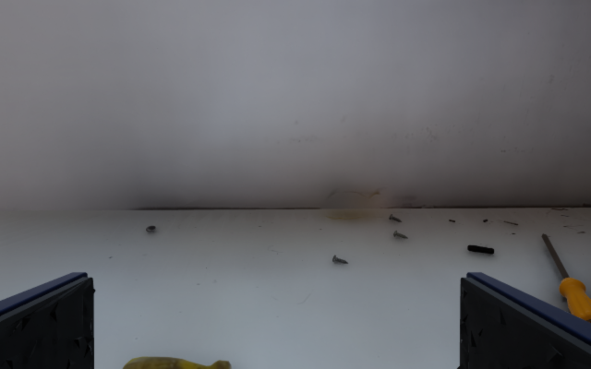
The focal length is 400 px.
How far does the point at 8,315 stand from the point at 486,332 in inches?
3.53

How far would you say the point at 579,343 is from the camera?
5.7 cm

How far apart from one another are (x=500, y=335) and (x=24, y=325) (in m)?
0.088

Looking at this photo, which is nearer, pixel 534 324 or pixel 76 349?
pixel 534 324

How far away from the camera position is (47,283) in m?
0.086

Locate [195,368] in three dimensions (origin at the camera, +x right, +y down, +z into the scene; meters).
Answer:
(-0.059, 0.108, 0.231)

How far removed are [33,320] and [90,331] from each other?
0.022 m

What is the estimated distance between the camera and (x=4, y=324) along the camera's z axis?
0.066 metres

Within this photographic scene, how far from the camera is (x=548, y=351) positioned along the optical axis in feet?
0.201

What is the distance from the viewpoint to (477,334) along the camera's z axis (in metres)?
0.086

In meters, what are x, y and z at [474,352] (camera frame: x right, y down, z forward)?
(0.040, 0.037, 0.088)

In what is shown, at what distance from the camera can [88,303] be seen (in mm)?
92

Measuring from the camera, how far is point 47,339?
7.7cm

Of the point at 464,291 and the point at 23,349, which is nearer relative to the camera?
the point at 23,349

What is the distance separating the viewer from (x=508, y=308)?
0.241ft

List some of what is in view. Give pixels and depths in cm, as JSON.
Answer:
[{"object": "yellow handled screwdriver", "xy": [575, 299], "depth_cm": 30.0}]
